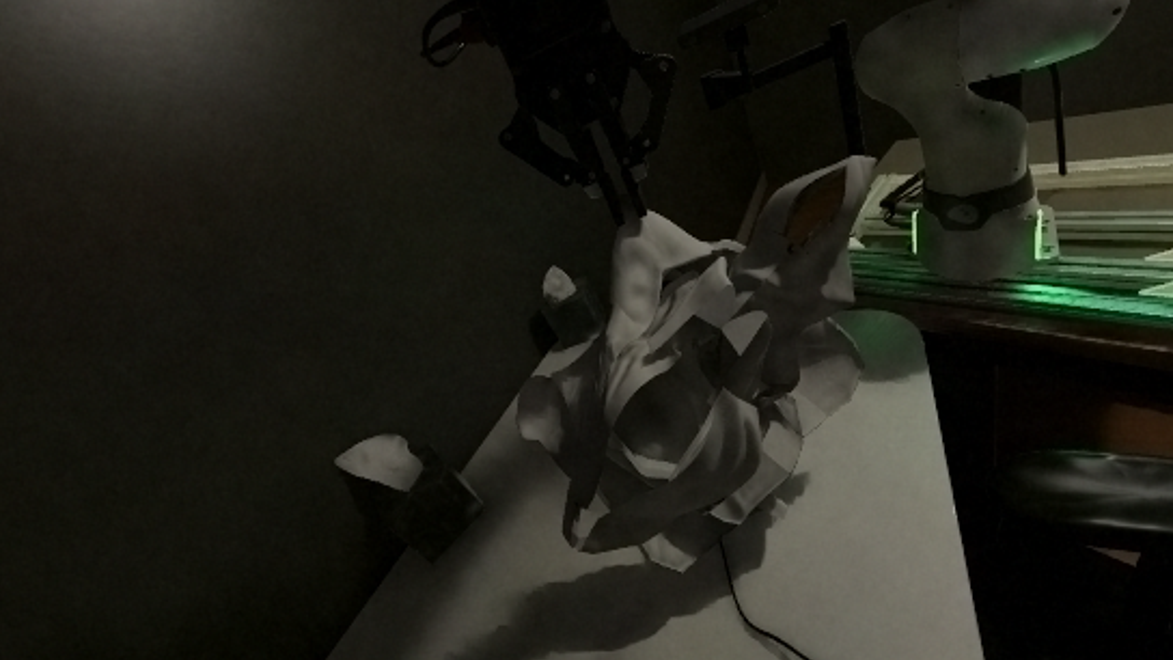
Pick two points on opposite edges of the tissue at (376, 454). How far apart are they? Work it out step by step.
True size ≈ 12.2 cm
Edge pixels: (351, 446), (422, 470)
Apparent size = sqrt((422 - 351)^2 + (470 - 446)^2) = 75 px
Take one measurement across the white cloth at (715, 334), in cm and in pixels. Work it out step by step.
True size ≈ 21.4 cm
Edge pixels: (605, 551), (795, 179)
Apparent size = sqrt((795 - 605)^2 + (551 - 179)^2) = 418 px
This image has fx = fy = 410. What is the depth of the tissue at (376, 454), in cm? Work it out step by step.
Depth = focal length * true size / apparent size = 410 * 12.2 / 75 = 66.7 cm
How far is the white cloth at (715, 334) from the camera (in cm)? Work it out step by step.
Depth = focal length * true size / apparent size = 410 * 21.4 / 418 = 21.0 cm
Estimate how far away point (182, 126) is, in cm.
56.3
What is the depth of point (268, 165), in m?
0.64
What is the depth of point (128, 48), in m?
0.53
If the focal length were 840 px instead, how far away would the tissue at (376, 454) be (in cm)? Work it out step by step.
Depth = focal length * true size / apparent size = 840 * 12.2 / 75 = 136.6 cm
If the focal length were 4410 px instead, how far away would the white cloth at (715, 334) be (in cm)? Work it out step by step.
Depth = focal length * true size / apparent size = 4410 * 21.4 / 418 = 225.8 cm
